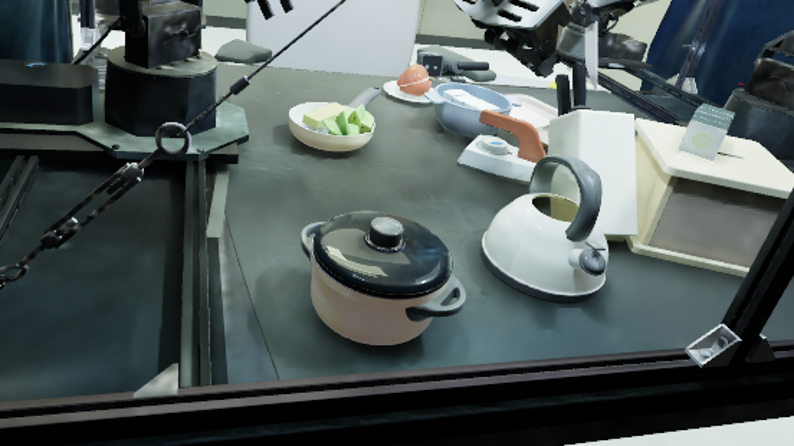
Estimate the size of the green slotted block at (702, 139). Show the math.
Actual size ≈ 3.9 cm
Opposite edges: (697, 155), (709, 121)
Size in the image = sqrt((709 - 697)^2 + (155 - 121)^2) = 36 px
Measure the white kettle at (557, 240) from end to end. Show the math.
Actual size ≈ 12.6 cm
Opposite edges: (518, 291), (602, 184)
Size in the image = sqrt((602 - 518)^2 + (291 - 184)^2) = 136 px
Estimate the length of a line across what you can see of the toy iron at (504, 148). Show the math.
Actual size ≈ 8.3 cm
Opposite edges: (495, 178), (515, 118)
Size in the image = sqrt((515 - 495)^2 + (178 - 118)^2) = 63 px
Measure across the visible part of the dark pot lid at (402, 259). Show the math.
Actual size ≈ 11.3 cm
Opposite edges: (313, 237), (451, 272)
Size in the image = sqrt((451 - 313)^2 + (272 - 237)^2) = 142 px
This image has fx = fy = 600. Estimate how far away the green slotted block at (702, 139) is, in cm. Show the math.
Distance from the camera = focal length * actual size / size in the image = 600 * 3.9 / 36 = 65.0 cm
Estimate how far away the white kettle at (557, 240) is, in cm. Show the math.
Distance from the camera = focal length * actual size / size in the image = 600 * 12.6 / 136 = 55.6 cm
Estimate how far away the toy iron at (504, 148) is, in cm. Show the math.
Distance from the camera = focal length * actual size / size in the image = 600 * 8.3 / 63 = 79.0 cm
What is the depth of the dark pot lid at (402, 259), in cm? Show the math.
Distance from the camera = focal length * actual size / size in the image = 600 * 11.3 / 142 = 47.7 cm
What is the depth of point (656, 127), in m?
0.725
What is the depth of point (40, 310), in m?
0.457
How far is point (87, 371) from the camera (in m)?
0.411
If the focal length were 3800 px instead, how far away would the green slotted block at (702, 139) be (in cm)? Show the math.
Distance from the camera = focal length * actual size / size in the image = 3800 * 3.9 / 36 = 411.7 cm
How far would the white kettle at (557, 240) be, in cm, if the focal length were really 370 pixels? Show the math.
Distance from the camera = focal length * actual size / size in the image = 370 * 12.6 / 136 = 34.3 cm
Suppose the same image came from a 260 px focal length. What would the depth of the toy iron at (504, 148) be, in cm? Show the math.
Distance from the camera = focal length * actual size / size in the image = 260 * 8.3 / 63 = 34.3 cm
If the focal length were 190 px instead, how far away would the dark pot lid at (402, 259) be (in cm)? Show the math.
Distance from the camera = focal length * actual size / size in the image = 190 * 11.3 / 142 = 15.1 cm
